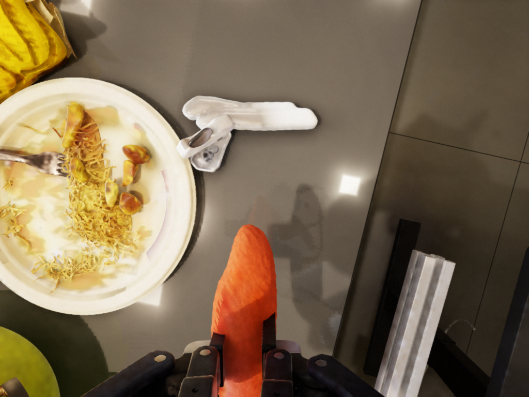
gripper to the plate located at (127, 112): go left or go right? The answer is left.
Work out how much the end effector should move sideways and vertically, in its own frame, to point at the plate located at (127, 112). It's 119 mm left and 149 mm up in the gripper's frame.
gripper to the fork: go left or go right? The answer is left.
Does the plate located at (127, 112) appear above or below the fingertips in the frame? The plate located at (127, 112) appears above the fingertips in the frame.
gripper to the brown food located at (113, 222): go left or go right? The answer is left.
